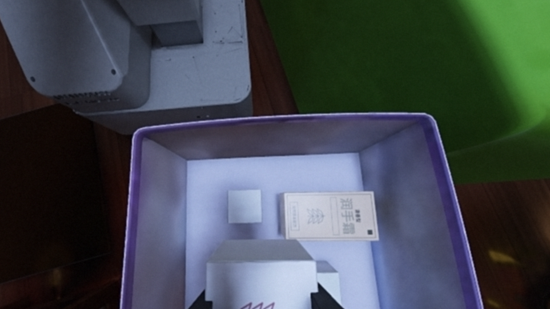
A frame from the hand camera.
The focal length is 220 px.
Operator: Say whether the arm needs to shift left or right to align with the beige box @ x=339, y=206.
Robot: Right.
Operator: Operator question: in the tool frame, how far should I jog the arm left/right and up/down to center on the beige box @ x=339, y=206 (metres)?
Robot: Right 0.086m and down 0.028m.
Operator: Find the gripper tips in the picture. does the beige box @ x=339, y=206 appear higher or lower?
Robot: Higher.
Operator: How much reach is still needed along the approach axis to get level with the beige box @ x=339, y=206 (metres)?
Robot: ~0.130m.
